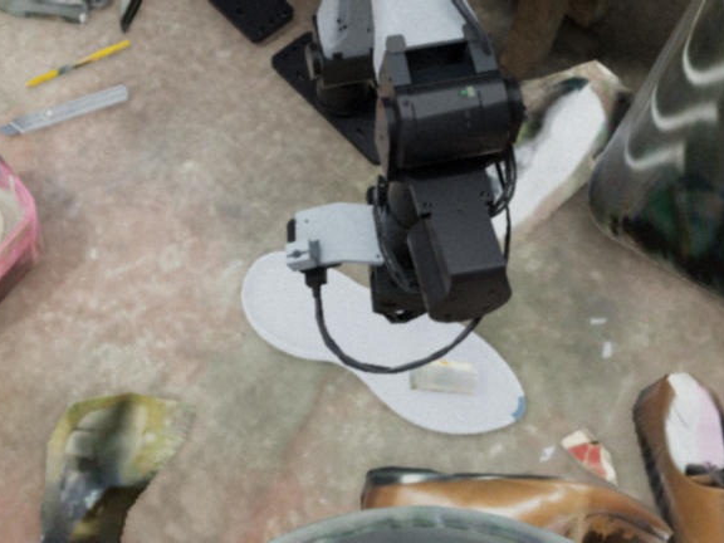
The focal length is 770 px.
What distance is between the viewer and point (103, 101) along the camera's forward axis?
0.933 meters

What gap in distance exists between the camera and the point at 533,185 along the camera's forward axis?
86.6cm

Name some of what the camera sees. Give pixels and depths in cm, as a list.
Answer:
- silver utility knife (108, 96): 93.6 cm

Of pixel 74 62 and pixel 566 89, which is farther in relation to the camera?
pixel 74 62

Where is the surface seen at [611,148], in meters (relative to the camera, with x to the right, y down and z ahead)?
(0.256, -0.126, 0.796)

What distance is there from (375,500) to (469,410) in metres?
0.141

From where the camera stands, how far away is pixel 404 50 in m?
0.459

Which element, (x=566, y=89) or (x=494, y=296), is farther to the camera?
(x=566, y=89)

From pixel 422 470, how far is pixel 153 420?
0.276 meters

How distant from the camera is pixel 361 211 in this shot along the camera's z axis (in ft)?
2.020

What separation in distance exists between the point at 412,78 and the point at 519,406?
1.485 ft

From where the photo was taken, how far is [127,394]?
30.96 inches

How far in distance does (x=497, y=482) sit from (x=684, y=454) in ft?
0.618

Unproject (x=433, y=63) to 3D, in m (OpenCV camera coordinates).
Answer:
(0.045, -0.131, 0.485)

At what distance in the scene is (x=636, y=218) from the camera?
0.794m

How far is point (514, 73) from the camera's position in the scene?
96.8cm

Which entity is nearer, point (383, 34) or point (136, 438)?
point (383, 34)

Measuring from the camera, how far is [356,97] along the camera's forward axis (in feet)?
2.957
